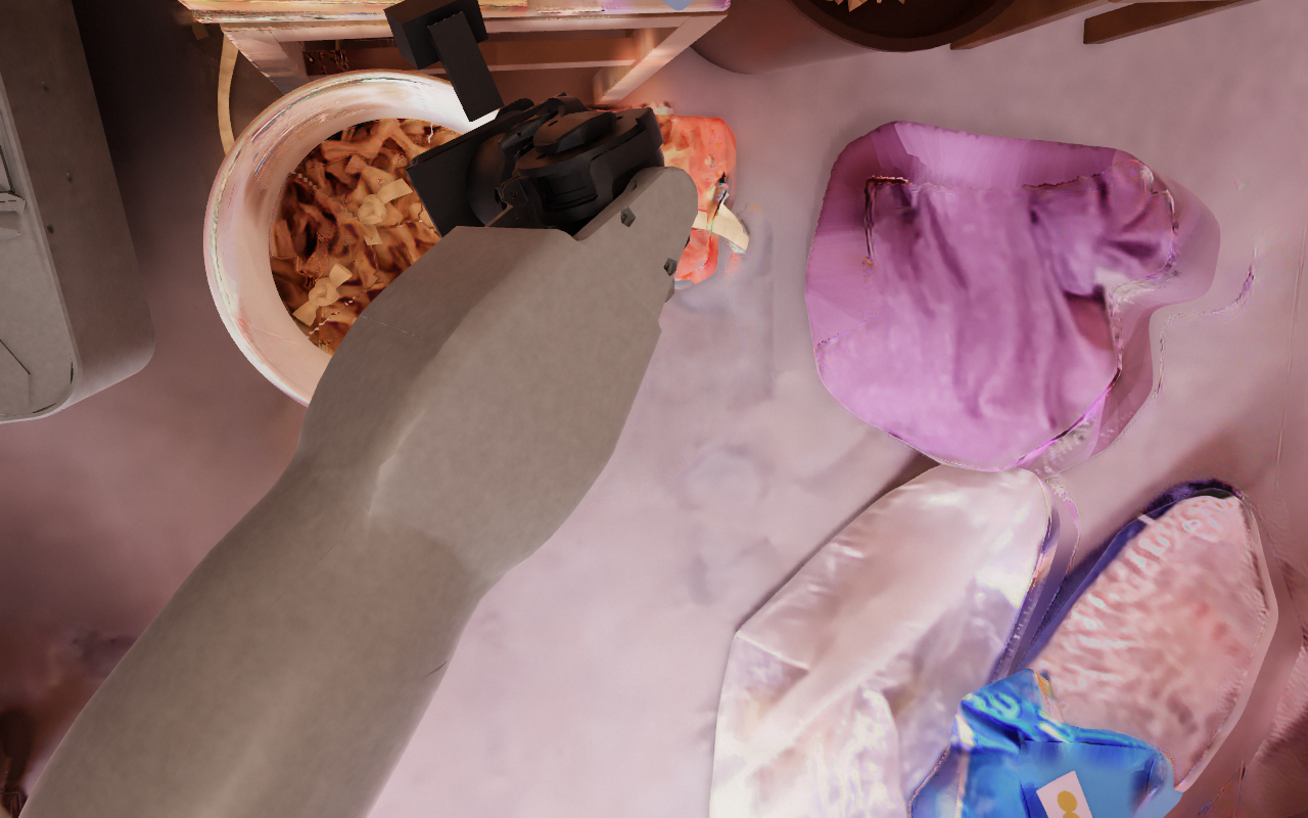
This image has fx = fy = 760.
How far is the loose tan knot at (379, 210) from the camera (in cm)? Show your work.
Physical size ~ 6.6 cm
Edges: (363, 237), (397, 180)
Size in the image = sqrt((397 - 363)**2 + (237 - 180)**2) = 66 px
Distance from the camera = focal length * physical size / size in the image = 760 * 6.6 / 66 = 76.0 cm
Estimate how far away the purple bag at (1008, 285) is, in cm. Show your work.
Physical size ~ 46.4 cm
Edges: (983, 471), (1029, 139)
Size in the image = sqrt((1029 - 983)**2 + (471 - 139)**2) = 335 px
Distance from the camera = focal length * physical size / size in the image = 760 * 46.4 / 335 = 105.3 cm
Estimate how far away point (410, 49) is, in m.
0.386
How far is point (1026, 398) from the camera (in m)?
1.094
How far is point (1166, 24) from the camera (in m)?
1.023
